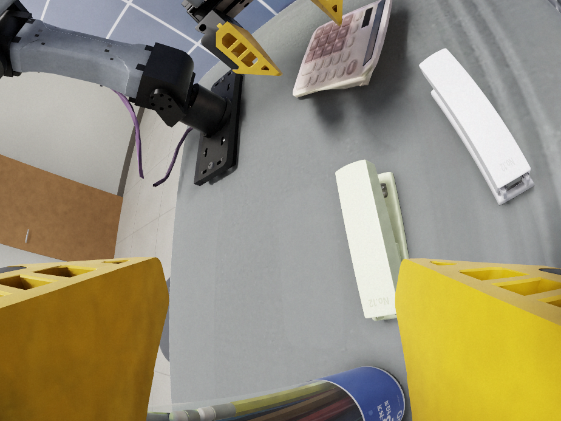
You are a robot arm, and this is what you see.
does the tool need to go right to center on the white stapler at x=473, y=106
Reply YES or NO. YES
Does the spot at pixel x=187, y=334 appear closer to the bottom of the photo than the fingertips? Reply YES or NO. YES.
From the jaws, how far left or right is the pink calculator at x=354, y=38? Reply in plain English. Approximately 6.9 cm to the right.
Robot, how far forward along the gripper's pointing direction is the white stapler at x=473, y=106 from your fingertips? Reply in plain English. 12.7 cm forward.
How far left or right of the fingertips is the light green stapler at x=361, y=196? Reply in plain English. From here, 5.0 cm to the right.
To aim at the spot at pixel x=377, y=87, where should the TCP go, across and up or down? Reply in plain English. About 8.7 cm to the right and 5.3 cm up.
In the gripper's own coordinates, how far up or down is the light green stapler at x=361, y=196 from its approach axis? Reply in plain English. The up/down offset of the light green stapler at x=361, y=196 from the tool axis, in the gripper frame, is 2.7 cm down.
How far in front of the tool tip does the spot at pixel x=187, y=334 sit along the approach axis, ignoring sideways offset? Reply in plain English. Estimated 23.5 cm.
